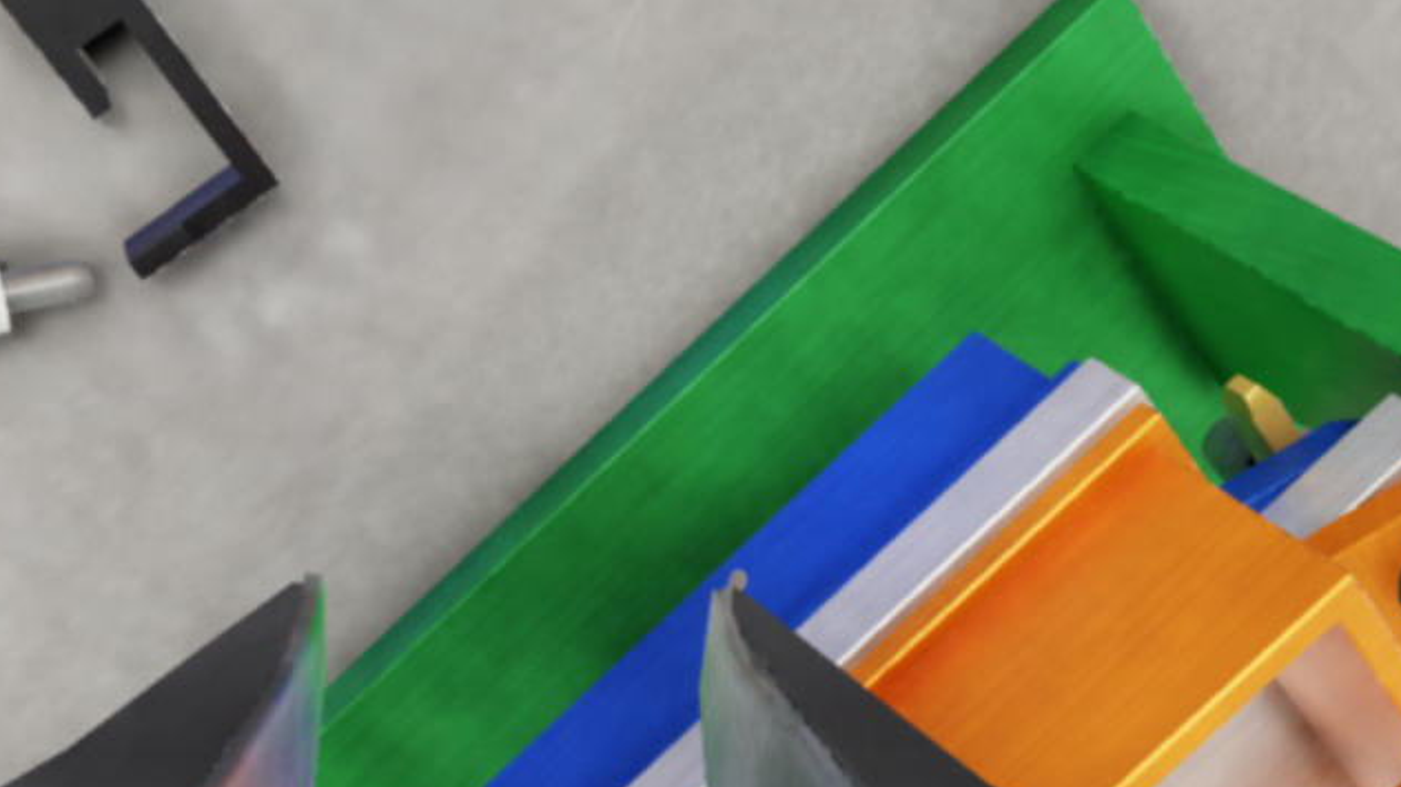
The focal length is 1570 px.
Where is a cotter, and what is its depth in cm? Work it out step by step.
Location: (1246, 404)
Opposite edges: (1234, 375), (1279, 449)
Apparent span = √((1279 − 1234)² + (449 − 375)²) = 87 px
True span ≈ 1.3 cm
Depth = focal length × true span / apparent span = 1570 × 1.3 / 87 = 23.5 cm
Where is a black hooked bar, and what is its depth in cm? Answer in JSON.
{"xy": [94, 3], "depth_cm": 21.4}
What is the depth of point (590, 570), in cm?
27.0
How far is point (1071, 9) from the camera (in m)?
0.262
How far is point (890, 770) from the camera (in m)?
0.098
